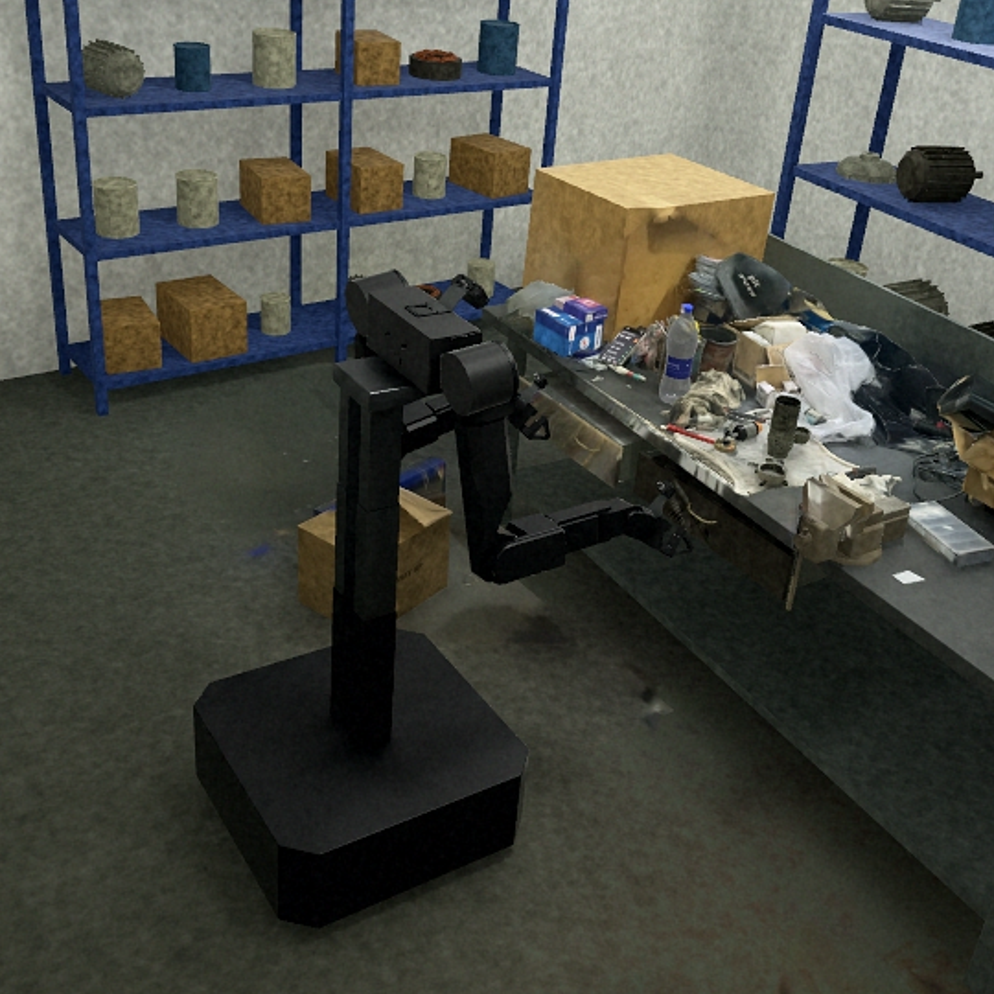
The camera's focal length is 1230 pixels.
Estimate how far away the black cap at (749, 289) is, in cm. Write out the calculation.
Physical size ≈ 15.9 cm
Endpoints: (732, 307), (771, 268)
Apparent size = √((771 − 732)² + (307 − 268)²) = 55 px
Distance from the camera = focal length × physical size / apparent size = 1230 × 15.9 / 55 = 355.6 cm
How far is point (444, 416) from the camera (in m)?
2.84
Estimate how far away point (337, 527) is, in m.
2.59
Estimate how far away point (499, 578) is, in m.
2.37
